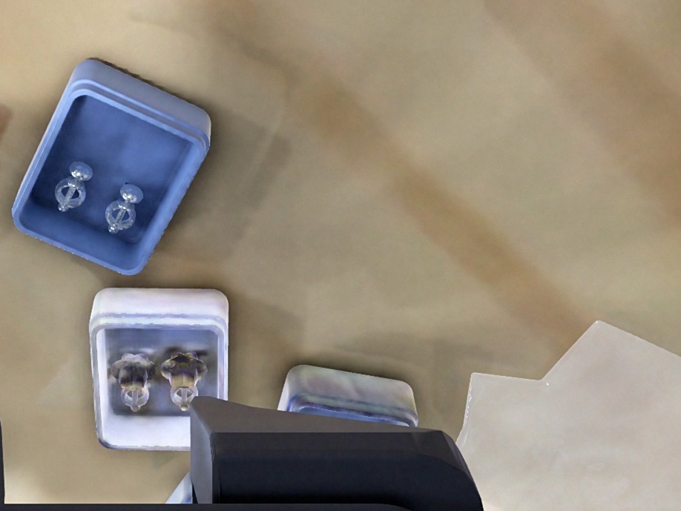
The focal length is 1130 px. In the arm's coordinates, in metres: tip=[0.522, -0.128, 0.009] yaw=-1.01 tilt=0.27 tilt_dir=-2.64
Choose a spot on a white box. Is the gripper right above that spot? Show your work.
White box: at (137, 343)
Spot straight below the gripper: (112, 369)
Gap right in the image: about 0.003 m
Gap up in the image: about 0.005 m
Image right, in the arm's axes = (cos(yaw), sin(yaw)) = (cos(-1.01), sin(-1.01)) = (0.532, -0.847)
Image up, in the arm's axes = (-sin(yaw), cos(yaw)) = (0.847, 0.532)
Move = gap right * image right + gap up * image up = 0.003 * (0.532, -0.847) + 0.005 * (0.847, 0.532) = (0.006, 0.000) m
Target = tip + move = (0.522, -0.128) + (0.006, 0.000) = (0.528, -0.128) m
Length of the move = sqrt(0.006^2 + 0.000^2) = 0.006 m
Lined up (within 0.02 m)? 0.006 < 0.02, so yes
